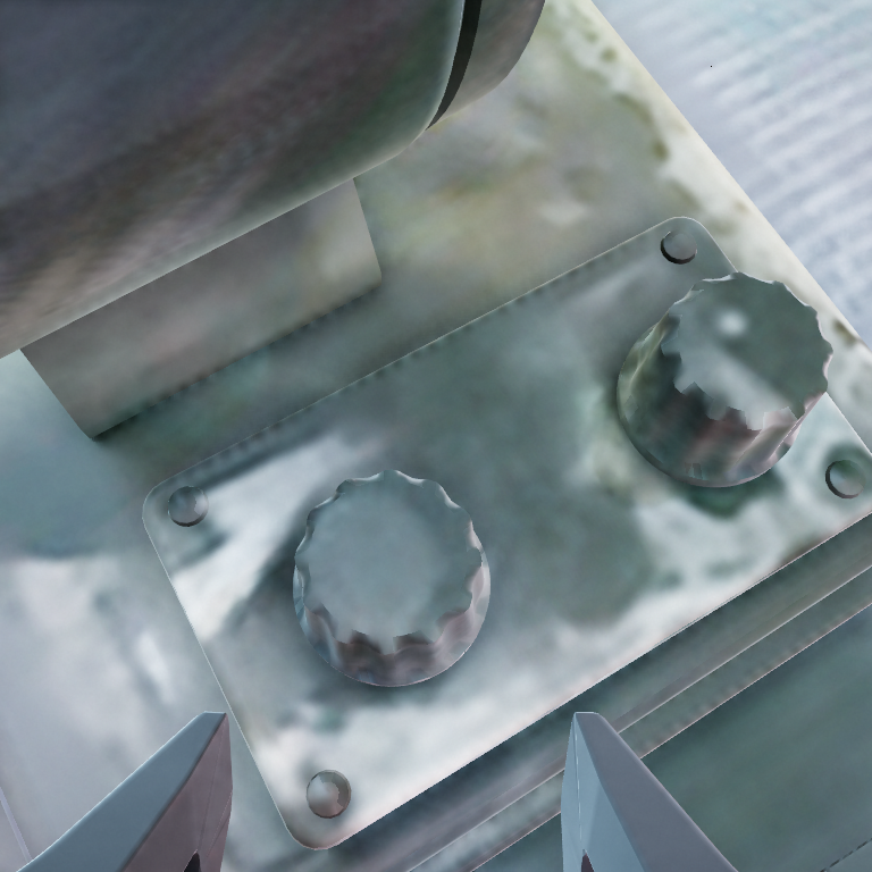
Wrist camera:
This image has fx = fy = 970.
What lateral and vertical jog brings the TCP onto the line toward the surface at [179, 360]? [centimeters] Left: 3.9 cm, then up: 2.3 cm.
By how much should the gripper move forward to bring its tips level with the surface at [179, 360]? [centimeters] 6.2 cm.
how far left or right do the fingers have to go to be in line with the surface at [82, 598]
[centimeters] Left: 5.2 cm.
Sideways and up-down adjustment to point the claw at the surface at [459, 147]? [centimeters] Right: 0.6 cm, then up: 5.0 cm.
For this image, determine the depth of the surface at [82, 598]. [centimeters] 15.2 cm.
Does the TCP fall short of the surface at [459, 147] after 5 cm along its heading? Yes or no? Yes.
